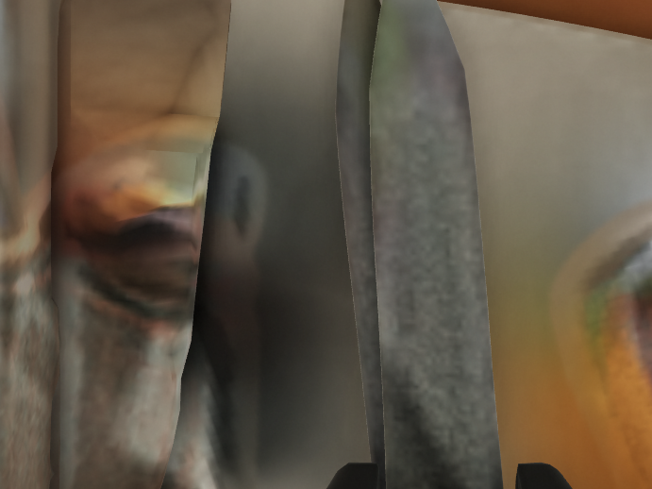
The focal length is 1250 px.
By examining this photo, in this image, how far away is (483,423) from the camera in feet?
0.345

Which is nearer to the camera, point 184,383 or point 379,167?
point 379,167

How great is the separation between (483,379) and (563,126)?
0.049 m

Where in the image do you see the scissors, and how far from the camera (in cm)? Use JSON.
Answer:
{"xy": [431, 359], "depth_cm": 10.4}

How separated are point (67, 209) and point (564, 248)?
0.191 ft

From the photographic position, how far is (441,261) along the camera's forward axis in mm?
103

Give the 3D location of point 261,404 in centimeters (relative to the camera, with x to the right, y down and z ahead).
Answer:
(-0.8, 1.9, 15.2)

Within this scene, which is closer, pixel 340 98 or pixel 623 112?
pixel 340 98

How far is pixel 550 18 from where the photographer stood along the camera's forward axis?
0.167 m

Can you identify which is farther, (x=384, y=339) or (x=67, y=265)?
(x=67, y=265)

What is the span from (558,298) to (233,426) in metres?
0.042

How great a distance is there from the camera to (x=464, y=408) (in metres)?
0.105

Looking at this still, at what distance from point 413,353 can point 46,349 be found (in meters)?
0.056

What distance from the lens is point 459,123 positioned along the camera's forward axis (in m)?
0.100

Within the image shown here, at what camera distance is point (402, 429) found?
106mm

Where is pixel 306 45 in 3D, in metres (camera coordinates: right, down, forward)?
(-0.002, -0.023, 0.143)

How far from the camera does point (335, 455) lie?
0.154 meters

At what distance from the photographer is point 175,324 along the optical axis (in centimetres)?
14.5
